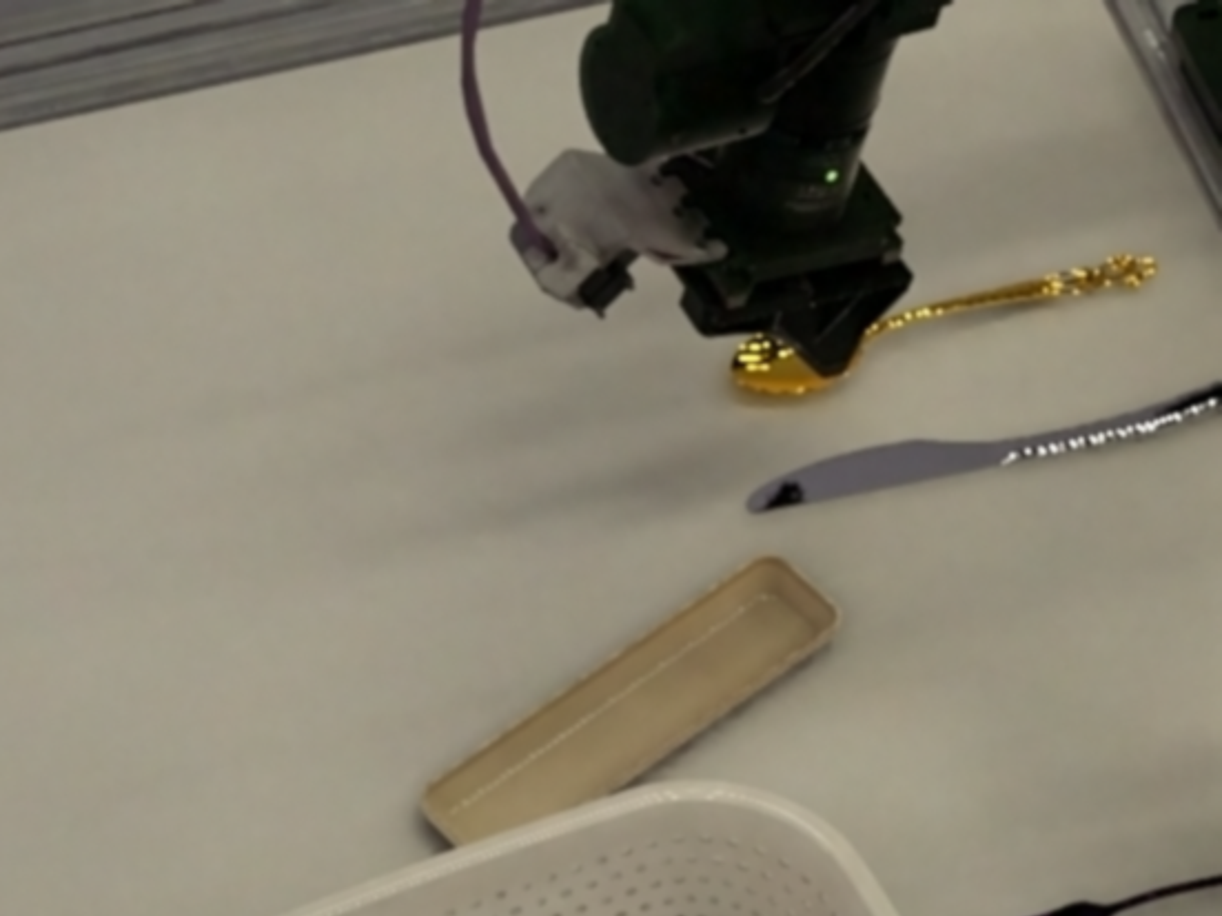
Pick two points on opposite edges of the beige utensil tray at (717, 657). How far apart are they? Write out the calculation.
Actual span ≈ 20.1 cm
Opposite edges: (448, 837), (813, 584)
Span in pixels = √((813 − 448)² + (837 − 584)²) = 444 px
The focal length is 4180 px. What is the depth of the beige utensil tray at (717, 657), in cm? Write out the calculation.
Depth = focal length × actual span / span in pixels = 4180 × 20.1 / 444 = 189.2 cm
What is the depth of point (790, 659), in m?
1.79
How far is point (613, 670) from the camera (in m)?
1.79
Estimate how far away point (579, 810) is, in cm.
166.1
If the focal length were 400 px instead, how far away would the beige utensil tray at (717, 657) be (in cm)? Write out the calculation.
Depth = focal length × actual span / span in pixels = 400 × 20.1 / 444 = 18.1 cm
